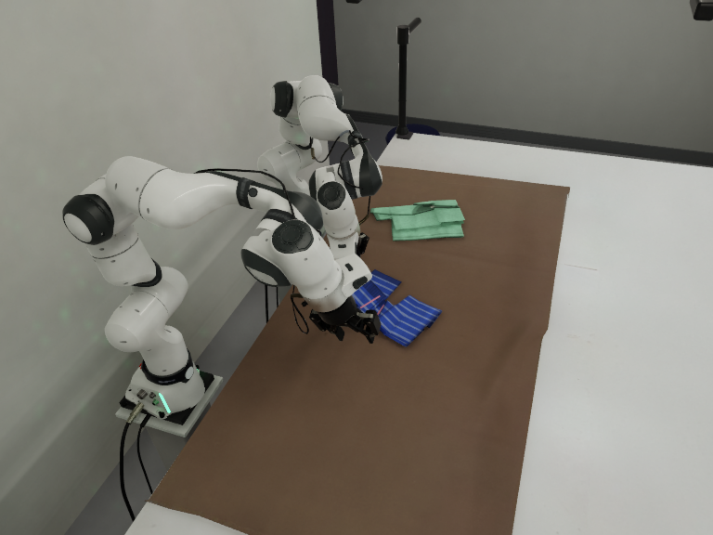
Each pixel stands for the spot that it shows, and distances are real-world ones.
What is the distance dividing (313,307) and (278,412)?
50.0 centimetres

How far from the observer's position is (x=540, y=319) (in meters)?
1.649

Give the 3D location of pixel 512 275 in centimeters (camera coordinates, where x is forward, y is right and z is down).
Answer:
(180.7, 49.9, 2.5)

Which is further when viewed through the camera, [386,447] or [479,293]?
[479,293]

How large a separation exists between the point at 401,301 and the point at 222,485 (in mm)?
719

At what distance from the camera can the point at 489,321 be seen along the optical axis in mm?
1652

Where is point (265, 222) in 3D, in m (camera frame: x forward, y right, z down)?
(1.031, -0.166, -0.082)

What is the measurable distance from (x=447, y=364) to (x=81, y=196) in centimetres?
97.6

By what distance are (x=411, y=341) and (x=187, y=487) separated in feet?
2.237

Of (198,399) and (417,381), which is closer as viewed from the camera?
(417,381)

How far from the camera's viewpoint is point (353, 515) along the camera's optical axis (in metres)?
1.221

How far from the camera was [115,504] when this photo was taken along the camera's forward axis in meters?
2.065

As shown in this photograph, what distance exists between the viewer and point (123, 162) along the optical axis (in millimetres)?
1084

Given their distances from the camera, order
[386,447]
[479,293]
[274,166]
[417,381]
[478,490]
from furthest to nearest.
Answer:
[274,166]
[479,293]
[417,381]
[386,447]
[478,490]

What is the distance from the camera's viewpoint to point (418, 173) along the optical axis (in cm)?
232.3

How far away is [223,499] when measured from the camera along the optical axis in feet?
4.146

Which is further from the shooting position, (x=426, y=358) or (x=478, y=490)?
(x=426, y=358)

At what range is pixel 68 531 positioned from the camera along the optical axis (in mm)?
1996

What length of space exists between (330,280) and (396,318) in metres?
0.679

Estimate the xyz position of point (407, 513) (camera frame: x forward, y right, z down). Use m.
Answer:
(1.221, 0.109, 0.529)

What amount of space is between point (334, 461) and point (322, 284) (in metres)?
0.536

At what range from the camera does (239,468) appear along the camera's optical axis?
4.332ft

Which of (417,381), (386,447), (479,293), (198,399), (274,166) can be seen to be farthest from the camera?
(274,166)
